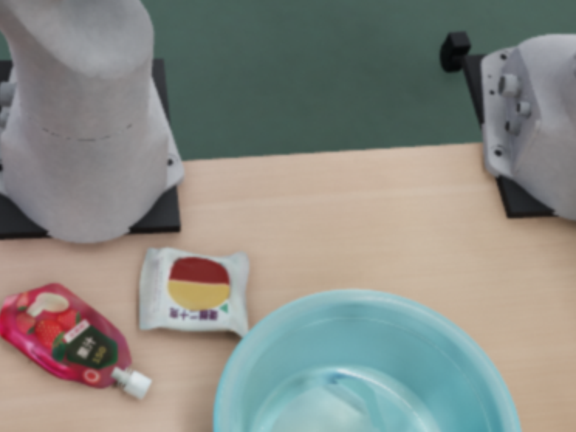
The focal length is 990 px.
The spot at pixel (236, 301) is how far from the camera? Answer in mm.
~884mm
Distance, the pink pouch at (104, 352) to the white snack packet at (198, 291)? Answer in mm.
~104mm
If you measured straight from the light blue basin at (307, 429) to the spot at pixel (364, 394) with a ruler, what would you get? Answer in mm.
~63mm
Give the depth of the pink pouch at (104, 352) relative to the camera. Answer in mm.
~826mm
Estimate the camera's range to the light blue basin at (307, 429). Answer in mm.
~848mm
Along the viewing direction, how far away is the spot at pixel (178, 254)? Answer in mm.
~890mm
